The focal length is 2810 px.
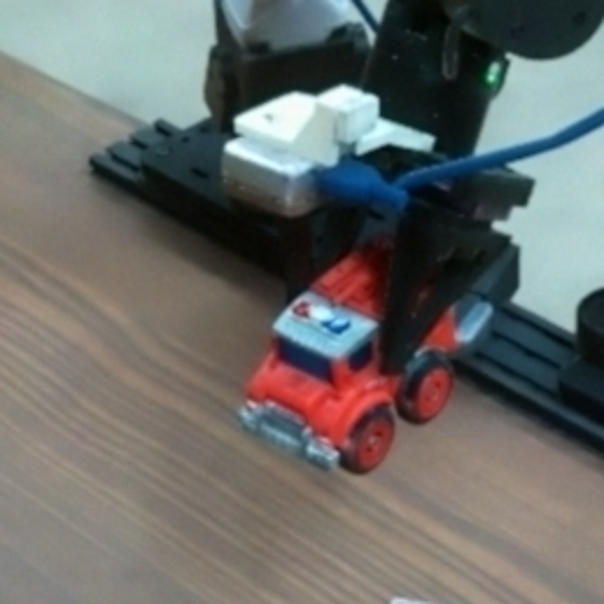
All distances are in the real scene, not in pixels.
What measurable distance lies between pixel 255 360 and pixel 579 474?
20.8cm

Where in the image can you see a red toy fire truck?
(329, 376)

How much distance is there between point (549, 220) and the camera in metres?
3.022

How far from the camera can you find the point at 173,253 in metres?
1.701

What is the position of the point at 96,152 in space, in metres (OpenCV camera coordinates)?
(-0.130, -0.094, 1.772)

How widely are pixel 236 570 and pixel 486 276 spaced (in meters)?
0.251

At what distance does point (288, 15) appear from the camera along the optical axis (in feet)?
5.063

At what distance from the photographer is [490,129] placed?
10.410 feet

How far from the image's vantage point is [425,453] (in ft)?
5.039

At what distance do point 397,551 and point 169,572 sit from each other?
0.394 feet

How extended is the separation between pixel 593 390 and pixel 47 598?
0.316 m

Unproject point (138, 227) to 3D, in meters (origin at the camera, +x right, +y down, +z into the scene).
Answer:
(-0.101, -0.046, 1.725)

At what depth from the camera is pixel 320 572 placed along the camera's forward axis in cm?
146.0

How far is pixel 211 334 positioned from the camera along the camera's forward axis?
163.2cm

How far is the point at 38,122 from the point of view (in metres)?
1.829
